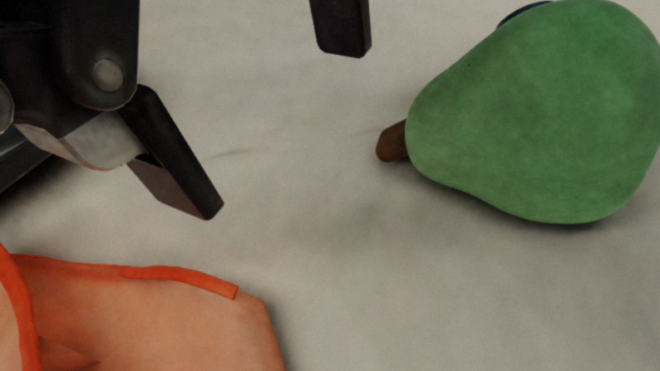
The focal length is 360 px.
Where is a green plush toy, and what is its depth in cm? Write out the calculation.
Position in the image: (537, 97)
Edges: (453, 63), (658, 147)
Apparent span = √((658 − 453)² + (147 − 63)²) = 222 px
Real span ≈ 6.3 cm
Depth = focal length × real span / apparent span = 360 × 6.3 / 222 = 10.2 cm
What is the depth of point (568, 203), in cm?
10.9
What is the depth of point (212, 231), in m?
0.15
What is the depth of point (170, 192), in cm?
9.3
